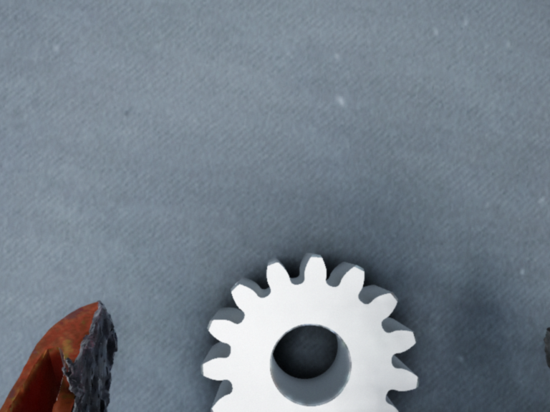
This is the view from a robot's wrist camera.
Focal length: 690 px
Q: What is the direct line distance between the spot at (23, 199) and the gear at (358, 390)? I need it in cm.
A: approx. 8.8cm
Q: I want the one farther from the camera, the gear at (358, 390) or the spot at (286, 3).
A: the spot at (286, 3)
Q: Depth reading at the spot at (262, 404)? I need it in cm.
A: approx. 13.2cm
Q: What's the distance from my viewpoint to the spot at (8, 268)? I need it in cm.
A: approx. 15.9cm
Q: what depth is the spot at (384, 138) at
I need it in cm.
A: approx. 16.1cm
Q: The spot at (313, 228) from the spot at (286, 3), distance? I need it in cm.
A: approx. 5.4cm
